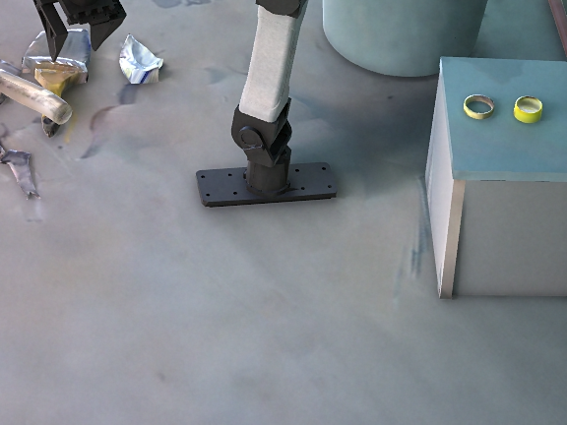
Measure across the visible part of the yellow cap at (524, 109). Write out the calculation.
Real span: about 3.9 cm
Edge pixels: (513, 109), (542, 109)
Apparent span = 542 - 513 = 29 px
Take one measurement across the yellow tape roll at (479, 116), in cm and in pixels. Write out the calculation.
Real span: about 4.5 cm
Edge pixels: (463, 106), (495, 106)
Apparent span = 495 - 463 = 32 px
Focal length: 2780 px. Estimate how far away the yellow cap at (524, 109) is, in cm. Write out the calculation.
Distance = focal length * real span / apparent span = 2780 * 3.9 / 29 = 373.9 cm
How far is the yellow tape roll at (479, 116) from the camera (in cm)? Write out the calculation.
Distance = focal length * real span / apparent span = 2780 * 4.5 / 32 = 390.9 cm
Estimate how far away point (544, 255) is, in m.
3.85
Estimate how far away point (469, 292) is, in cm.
389.5
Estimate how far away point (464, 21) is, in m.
4.21
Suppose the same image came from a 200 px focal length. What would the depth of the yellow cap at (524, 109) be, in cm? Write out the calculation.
Distance = focal length * real span / apparent span = 200 * 3.9 / 29 = 26.9 cm
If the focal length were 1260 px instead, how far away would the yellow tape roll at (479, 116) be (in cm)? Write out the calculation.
Distance = focal length * real span / apparent span = 1260 * 4.5 / 32 = 177.2 cm
